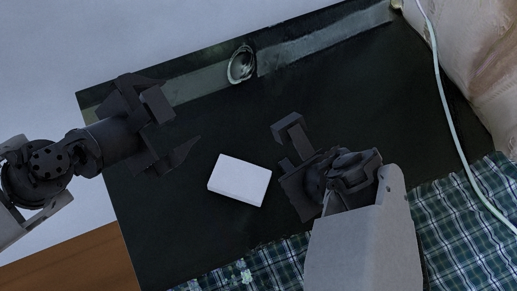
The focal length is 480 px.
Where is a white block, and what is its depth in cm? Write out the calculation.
Position in the image: (248, 181)
Edges: (213, 170), (266, 189)
Size in pixels = sqrt((266 - 213)^2 + (189 - 170)^2) = 56 px
Physical size ≈ 9.1 cm
Distance from the camera = focal length * physical size / size in pixels = 480 * 9.1 / 56 = 78.0 cm
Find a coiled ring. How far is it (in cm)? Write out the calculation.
Position in the image: (251, 52)
Edges: (230, 59), (250, 69)
Size in pixels = sqrt((250 - 230)^2 + (69 - 59)^2) = 22 px
Physical size ≈ 4.2 cm
Distance from the camera = focal length * physical size / size in pixels = 480 * 4.2 / 22 = 91.6 cm
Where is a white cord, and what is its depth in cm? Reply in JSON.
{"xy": [508, 224], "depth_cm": 76.2}
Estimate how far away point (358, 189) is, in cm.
51.2
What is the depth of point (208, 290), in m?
0.711
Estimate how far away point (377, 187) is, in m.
0.518
